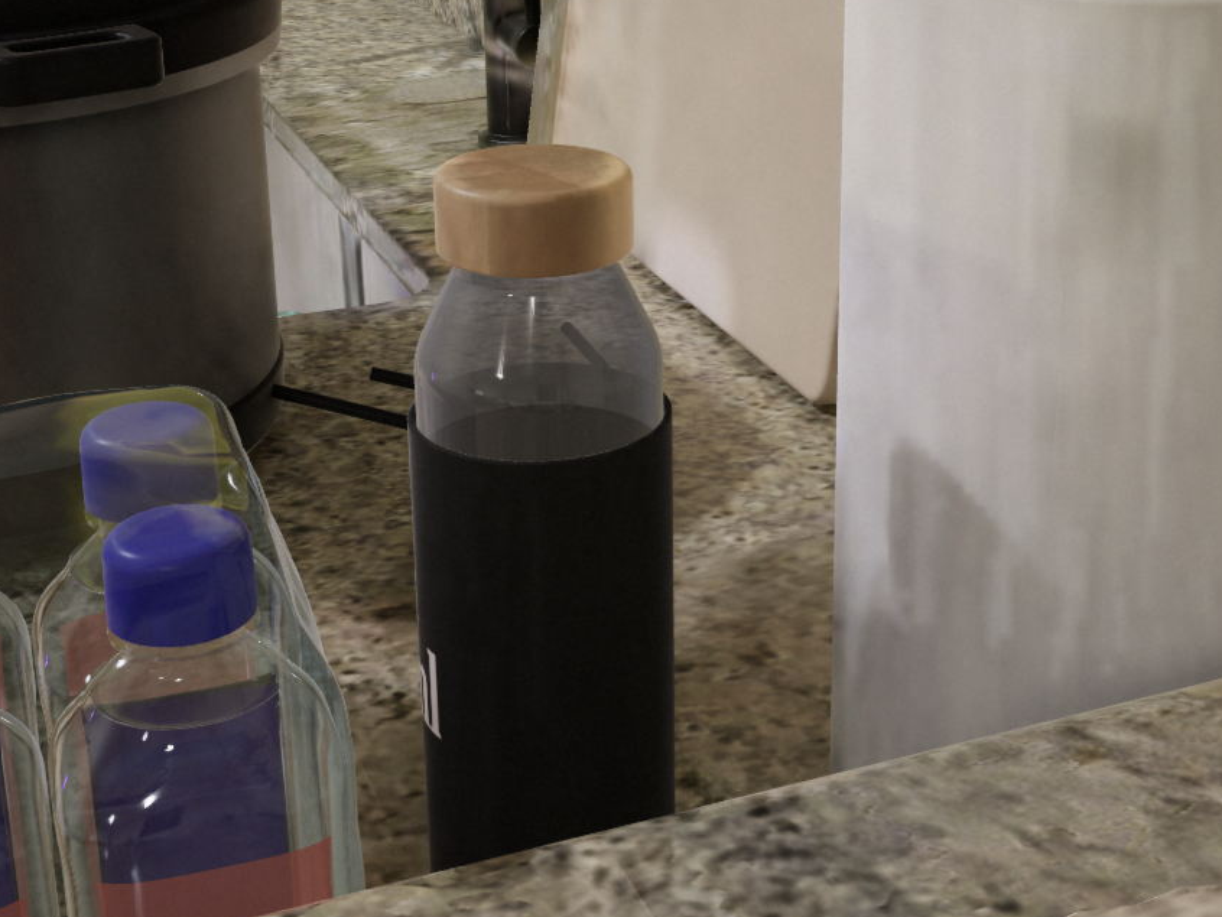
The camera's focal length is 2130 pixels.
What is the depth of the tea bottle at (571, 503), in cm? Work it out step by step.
Physical size: about 6.7 cm
Edges: (411, 512), (672, 498)
Apparent size = sqrt((672 - 411)^2 + (512 - 498)^2) = 261 px
Distance from the camera = focal length * physical size / apparent size = 2130 * 6.7 / 261 = 54.7 cm
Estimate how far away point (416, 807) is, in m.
0.672
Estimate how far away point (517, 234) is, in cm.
51.6
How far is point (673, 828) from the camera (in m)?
0.459
